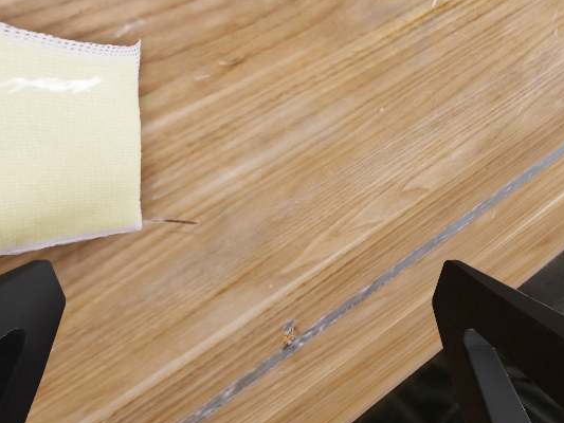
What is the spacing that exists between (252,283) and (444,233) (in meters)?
0.236

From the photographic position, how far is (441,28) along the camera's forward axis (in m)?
0.268

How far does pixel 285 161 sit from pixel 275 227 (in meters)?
0.052

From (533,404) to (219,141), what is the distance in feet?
1.789

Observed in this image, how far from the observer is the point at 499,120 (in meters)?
0.365

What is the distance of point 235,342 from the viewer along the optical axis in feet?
1.041

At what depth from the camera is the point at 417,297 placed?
0.459 metres

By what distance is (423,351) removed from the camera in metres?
0.558

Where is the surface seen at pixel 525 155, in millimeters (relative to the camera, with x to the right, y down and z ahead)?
(268, -61, 427)

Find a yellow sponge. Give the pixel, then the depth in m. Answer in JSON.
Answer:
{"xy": [36, 106], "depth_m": 0.145}

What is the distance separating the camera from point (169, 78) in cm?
18.7

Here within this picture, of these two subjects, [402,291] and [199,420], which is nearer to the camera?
[199,420]

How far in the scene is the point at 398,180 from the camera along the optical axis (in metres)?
0.327

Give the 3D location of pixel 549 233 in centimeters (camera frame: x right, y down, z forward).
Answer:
(40.7, 3.3, 59.2)

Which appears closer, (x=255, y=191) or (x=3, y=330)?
(x=3, y=330)

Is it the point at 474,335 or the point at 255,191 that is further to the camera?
the point at 255,191

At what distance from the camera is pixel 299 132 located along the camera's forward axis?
9.71 inches

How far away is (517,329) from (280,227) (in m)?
0.221
